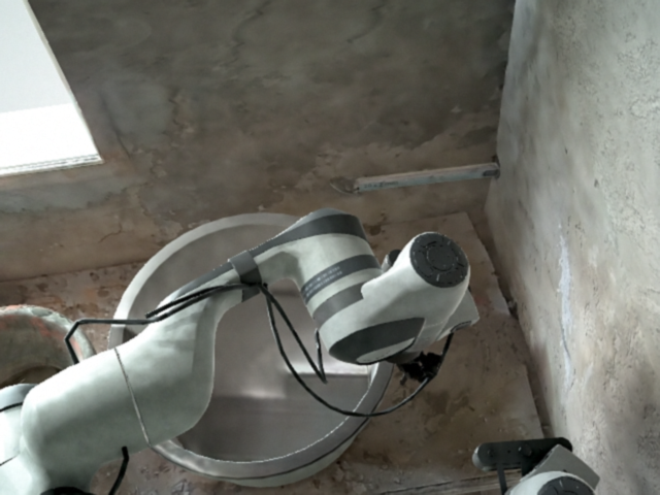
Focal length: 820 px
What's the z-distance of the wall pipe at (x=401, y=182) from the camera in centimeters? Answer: approximately 151.2 centimeters
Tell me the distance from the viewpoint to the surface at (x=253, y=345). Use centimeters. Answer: approximately 153.8 centimeters
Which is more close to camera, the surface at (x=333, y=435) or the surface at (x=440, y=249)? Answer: the surface at (x=440, y=249)
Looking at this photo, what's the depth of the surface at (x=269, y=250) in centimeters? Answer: approximately 91.7 centimeters
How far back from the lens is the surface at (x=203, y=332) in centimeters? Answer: approximately 85.7 centimeters
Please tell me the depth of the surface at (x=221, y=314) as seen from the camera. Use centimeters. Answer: approximately 91.0 centimeters
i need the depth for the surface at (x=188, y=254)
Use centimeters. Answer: approximately 143.5 centimeters
